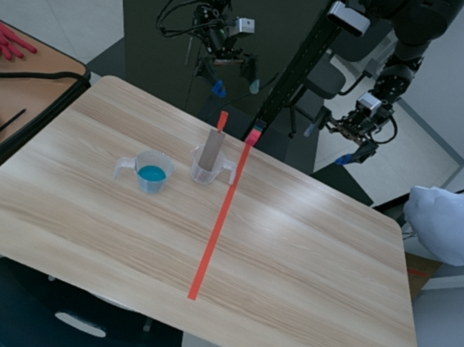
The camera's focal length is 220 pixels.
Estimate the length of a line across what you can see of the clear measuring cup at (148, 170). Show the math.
True size ≈ 12.5 cm
Opposite edges: (119, 158), (168, 178)
Apparent size = √((168 - 119)² + (178 - 158)²) = 53 px
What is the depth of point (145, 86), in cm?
149.5
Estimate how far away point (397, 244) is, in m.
0.790
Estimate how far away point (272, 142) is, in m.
1.173
